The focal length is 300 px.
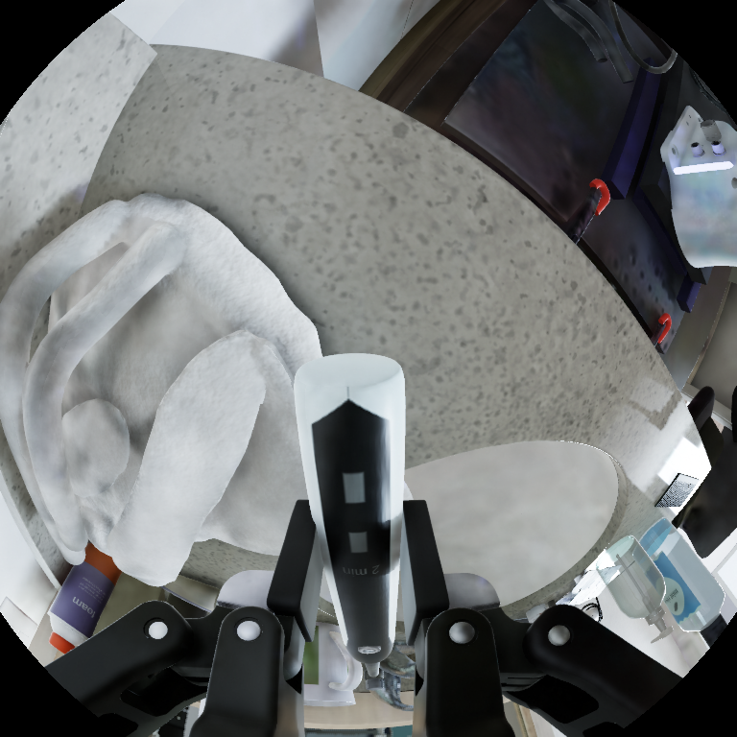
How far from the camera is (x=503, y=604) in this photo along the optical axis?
0.35m

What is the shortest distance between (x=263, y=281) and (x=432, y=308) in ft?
0.27

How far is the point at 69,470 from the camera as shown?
13.9cm

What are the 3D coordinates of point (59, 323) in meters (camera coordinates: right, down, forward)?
(-0.137, -0.020, 0.083)

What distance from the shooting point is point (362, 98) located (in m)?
0.11

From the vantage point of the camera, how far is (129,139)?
0.319ft

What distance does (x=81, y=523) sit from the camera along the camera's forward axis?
0.11 meters

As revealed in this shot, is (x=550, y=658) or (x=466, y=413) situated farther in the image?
(x=466, y=413)

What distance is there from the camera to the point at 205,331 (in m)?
0.13

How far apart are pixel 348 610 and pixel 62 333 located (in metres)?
0.16

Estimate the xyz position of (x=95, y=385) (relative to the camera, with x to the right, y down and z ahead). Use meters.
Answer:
(-0.167, 0.010, 0.133)

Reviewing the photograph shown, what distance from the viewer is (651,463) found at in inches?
8.77

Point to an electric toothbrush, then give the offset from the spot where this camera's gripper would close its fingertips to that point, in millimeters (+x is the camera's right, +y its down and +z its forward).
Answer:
(359, 402), offset (1, -41, -31)

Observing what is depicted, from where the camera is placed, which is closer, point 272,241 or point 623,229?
point 272,241

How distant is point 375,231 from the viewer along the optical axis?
0.13 metres

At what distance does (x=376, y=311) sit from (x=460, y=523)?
423 millimetres

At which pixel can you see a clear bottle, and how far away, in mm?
(627, 559), 247 mm

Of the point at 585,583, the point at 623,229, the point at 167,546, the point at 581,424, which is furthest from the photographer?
the point at 585,583

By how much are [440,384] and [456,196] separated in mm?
100
